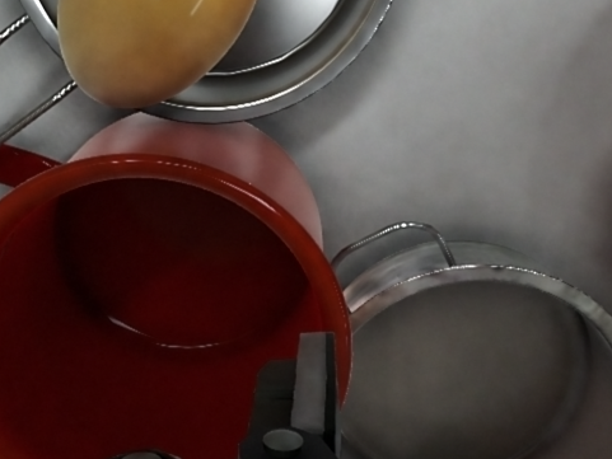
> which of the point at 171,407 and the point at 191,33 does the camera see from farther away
the point at 171,407
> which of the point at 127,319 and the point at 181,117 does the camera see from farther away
the point at 127,319
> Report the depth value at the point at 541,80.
259 millimeters
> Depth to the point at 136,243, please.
271 millimeters
